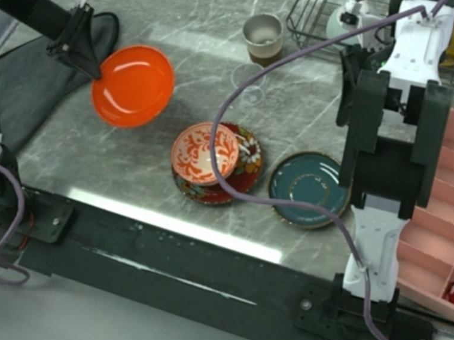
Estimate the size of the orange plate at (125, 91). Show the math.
Actual size ≈ 15.2 cm
Edges: (101, 118), (164, 54)
Size in pixels = √((164 − 101)² + (118 − 54)²) = 90 px
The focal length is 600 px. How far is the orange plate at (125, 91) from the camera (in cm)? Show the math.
Depth = focal length × actual size ÷ size in pixels = 600 × 15.2 ÷ 90 = 101.3 cm
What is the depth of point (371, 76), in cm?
58.1
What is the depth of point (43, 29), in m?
0.989
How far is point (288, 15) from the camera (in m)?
1.082
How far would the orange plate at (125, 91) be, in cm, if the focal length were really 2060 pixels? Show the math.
Depth = focal length × actual size ÷ size in pixels = 2060 × 15.2 ÷ 90 = 347.9 cm
